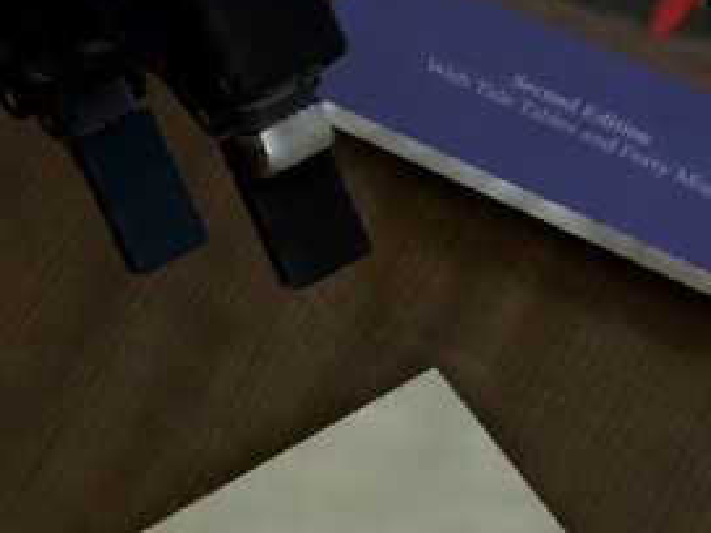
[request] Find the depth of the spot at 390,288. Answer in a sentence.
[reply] It's 0.872 meters away.
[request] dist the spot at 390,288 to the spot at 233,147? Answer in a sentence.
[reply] They're about 0.194 meters apart.
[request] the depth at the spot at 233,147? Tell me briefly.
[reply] Close to 0.684 meters.
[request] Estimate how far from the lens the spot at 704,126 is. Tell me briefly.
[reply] Maybe 0.873 meters.
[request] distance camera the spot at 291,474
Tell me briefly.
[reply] Around 0.820 meters.
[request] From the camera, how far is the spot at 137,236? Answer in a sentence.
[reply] The camera is 0.773 meters from the spot at 137,236.
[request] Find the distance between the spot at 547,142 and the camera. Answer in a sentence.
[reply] The camera is 0.871 meters from the spot at 547,142.
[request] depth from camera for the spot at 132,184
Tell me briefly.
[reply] Maybe 0.772 meters.
